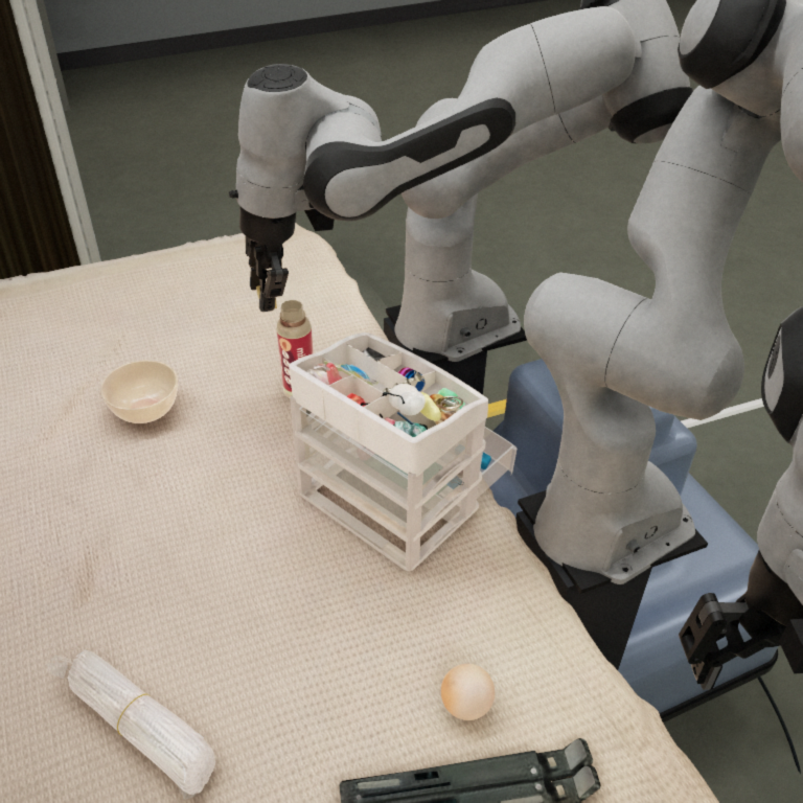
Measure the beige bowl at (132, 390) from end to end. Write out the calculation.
Actual size ≈ 11.7 cm
Edge pixels: (100, 391), (176, 391)
Size in pixels = 176 - 100 = 76 px
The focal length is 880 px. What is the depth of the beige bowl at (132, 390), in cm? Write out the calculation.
Distance from the camera = focal length * actual size / size in pixels = 880 * 11.7 / 76 = 135.5 cm
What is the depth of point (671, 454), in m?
1.426
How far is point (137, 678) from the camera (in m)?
1.050
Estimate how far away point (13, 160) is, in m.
1.842
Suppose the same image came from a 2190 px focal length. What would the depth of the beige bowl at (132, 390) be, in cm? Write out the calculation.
Distance from the camera = focal length * actual size / size in pixels = 2190 * 11.7 / 76 = 337.1 cm
